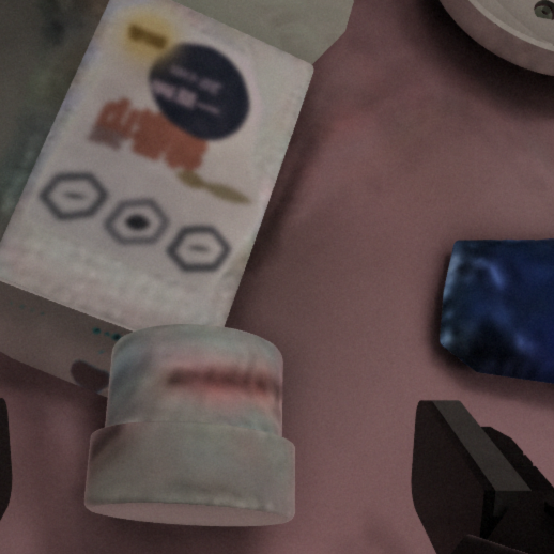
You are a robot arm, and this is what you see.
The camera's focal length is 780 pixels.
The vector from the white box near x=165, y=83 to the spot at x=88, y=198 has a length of 45 mm.
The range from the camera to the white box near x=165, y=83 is 246 mm.
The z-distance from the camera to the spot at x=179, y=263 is 236 mm.
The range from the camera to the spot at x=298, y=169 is 265 mm.
